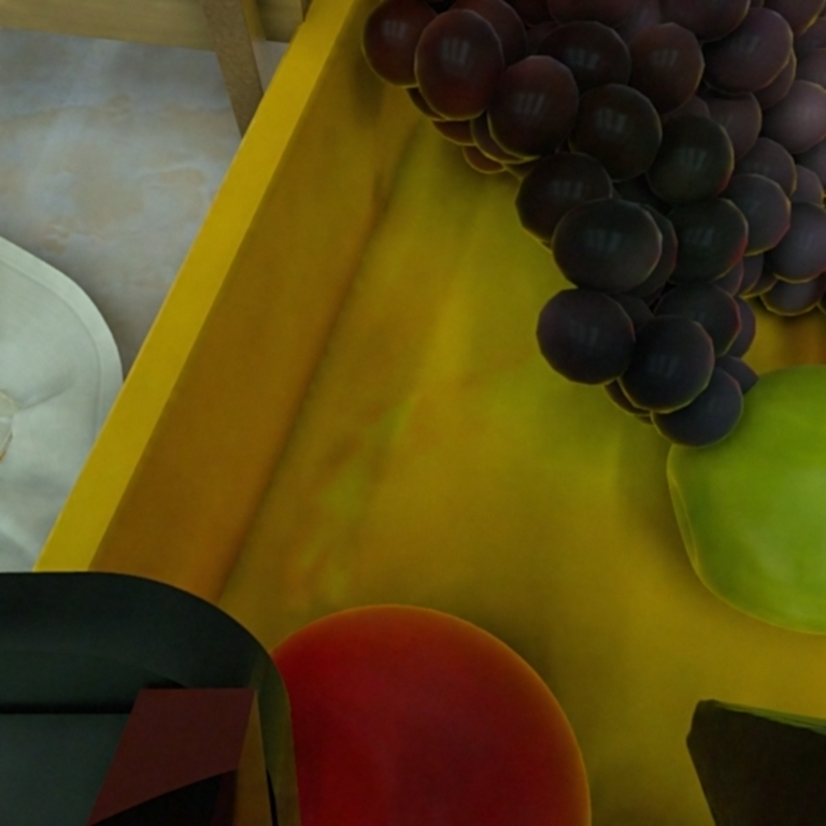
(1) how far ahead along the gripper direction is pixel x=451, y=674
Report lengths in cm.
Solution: 1.1
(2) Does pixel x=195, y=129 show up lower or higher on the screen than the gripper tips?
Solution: higher
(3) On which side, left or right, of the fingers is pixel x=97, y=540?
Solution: left
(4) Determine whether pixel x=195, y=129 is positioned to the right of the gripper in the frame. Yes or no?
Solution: no
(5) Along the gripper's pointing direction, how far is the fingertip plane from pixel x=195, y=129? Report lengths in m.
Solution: 0.170
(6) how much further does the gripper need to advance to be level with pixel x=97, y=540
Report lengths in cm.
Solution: 2.9
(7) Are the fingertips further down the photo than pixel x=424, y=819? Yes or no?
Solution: no
